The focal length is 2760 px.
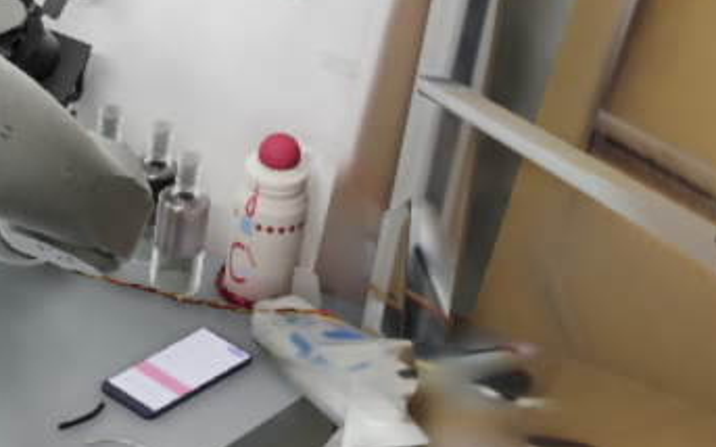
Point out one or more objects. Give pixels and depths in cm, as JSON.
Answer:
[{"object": "phone", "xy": [180, 379], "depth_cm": 271.6}, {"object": "open glass bottle", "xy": [186, 214], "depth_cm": 279.2}]

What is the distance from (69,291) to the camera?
9.291 feet

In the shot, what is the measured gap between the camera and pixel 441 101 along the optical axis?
271.2 cm

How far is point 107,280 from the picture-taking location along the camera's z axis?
2858 millimetres

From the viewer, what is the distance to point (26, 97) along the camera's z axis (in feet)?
6.85

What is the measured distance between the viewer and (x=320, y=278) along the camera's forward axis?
289.1 centimetres

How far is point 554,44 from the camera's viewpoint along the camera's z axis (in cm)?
287.0

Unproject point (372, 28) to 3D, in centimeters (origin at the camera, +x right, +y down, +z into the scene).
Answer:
(1.4, -19.2, 273.8)

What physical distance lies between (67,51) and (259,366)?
37.0cm

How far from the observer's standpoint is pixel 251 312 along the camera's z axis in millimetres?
2806

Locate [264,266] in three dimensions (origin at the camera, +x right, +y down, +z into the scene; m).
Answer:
(-0.096, 0.044, 2.822)

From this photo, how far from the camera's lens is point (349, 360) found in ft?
8.97
